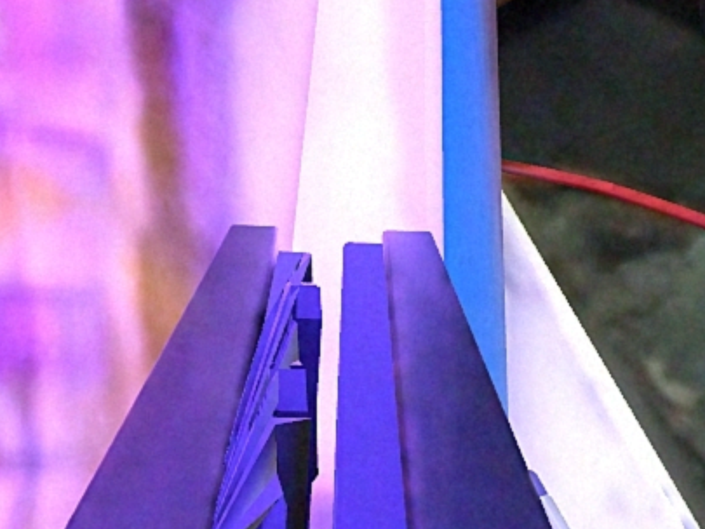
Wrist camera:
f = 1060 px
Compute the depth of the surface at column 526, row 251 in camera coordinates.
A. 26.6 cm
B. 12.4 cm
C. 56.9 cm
A.
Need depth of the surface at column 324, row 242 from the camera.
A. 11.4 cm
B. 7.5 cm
A.
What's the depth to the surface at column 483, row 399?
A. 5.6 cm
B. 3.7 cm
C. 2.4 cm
A.
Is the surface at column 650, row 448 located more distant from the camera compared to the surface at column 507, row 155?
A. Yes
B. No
B.
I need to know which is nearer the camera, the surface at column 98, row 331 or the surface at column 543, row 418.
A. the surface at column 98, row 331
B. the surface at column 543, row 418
A.
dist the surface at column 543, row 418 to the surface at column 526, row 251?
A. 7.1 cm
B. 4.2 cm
B.
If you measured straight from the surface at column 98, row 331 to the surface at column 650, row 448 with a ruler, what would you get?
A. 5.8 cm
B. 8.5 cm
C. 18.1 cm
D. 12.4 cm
C.
